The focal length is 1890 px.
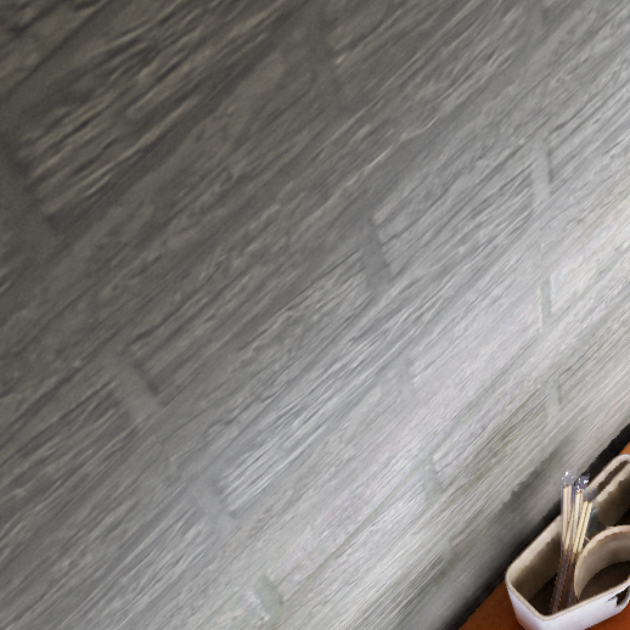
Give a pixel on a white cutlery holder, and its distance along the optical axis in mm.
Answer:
[614, 566], 1860 mm

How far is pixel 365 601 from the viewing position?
63.41 inches

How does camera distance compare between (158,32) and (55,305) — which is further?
(55,305)

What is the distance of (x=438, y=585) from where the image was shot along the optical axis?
1.773 m

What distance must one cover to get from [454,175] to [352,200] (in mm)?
112

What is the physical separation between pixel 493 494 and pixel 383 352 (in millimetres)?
497

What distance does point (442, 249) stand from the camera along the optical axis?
1.203 m

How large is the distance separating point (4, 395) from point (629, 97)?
0.566m

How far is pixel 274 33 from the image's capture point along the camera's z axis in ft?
2.833

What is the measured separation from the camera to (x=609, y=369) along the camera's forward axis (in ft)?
5.693

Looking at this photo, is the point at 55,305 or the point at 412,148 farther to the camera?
the point at 412,148

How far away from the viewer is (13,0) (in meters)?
0.704

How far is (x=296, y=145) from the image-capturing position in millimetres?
952

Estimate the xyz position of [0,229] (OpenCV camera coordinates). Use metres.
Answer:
(-0.130, -0.035, 0.797)

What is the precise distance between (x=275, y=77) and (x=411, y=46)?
115mm

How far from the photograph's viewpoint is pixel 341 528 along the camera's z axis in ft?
4.668

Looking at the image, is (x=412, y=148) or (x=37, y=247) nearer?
(x=37, y=247)

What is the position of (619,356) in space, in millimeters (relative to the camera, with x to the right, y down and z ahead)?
(282, 38, 1734)
